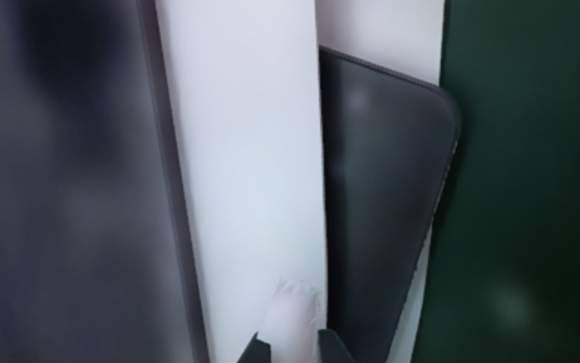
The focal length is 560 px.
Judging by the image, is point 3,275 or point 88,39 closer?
point 88,39

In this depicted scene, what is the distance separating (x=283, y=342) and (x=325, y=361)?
10 mm

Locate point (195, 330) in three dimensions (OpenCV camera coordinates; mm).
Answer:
(-19, 30, 113)

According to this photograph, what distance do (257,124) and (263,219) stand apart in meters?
0.02

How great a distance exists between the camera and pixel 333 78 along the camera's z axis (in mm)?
101

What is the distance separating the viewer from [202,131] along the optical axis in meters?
0.10

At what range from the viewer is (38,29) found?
10.5cm

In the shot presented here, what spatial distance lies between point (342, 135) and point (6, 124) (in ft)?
0.23

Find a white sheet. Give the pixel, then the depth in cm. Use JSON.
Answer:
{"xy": [348, 15], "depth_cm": 10.2}

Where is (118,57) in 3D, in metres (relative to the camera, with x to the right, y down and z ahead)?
(-0.031, -0.022, 0.101)

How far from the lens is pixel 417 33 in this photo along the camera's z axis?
99 mm

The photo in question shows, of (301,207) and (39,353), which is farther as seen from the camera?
(39,353)

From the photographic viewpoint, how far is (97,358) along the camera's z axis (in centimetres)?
12.4

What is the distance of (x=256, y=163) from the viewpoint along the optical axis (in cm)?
10.3

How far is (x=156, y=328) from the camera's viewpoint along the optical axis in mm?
115

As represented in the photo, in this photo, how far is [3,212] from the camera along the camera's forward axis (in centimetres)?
12.2

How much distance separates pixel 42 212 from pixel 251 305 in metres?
0.05
